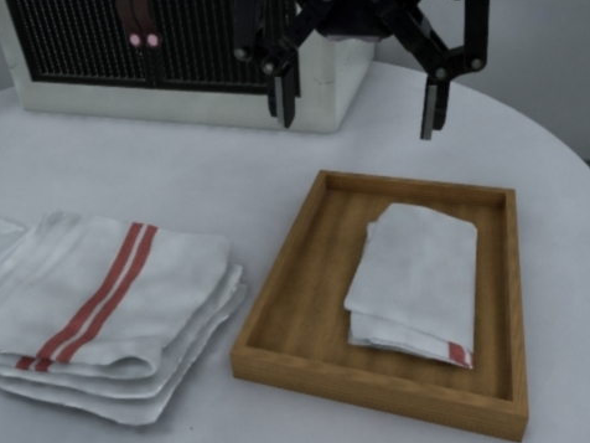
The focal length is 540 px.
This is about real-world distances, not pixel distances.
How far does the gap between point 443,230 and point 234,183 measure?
23.0cm

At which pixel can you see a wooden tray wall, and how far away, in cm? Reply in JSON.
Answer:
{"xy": [253, 335], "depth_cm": 37.4}

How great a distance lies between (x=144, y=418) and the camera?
32.7 centimetres

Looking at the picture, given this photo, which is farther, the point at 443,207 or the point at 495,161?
the point at 495,161

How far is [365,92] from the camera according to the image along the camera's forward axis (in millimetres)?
755

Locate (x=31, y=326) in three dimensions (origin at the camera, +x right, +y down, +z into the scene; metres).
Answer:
(-0.183, 0.073, 0.372)

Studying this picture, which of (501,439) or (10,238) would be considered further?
(10,238)

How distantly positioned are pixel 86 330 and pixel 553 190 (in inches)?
17.27

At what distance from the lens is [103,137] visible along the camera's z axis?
0.69 meters

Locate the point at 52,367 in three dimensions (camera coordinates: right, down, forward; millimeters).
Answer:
(-155, 93, 343)

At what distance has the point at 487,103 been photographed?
70.2 cm

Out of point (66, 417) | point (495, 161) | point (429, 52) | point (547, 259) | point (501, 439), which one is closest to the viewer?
point (429, 52)

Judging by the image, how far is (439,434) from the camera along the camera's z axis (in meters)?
0.33

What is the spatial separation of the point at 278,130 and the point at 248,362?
37.6cm

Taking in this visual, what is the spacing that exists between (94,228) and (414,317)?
266 millimetres

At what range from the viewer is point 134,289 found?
404 mm

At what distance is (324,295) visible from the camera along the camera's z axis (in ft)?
1.37

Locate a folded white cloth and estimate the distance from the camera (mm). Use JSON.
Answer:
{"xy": [431, 282], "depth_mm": 403}

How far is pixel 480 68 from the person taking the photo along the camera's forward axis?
0.977 ft
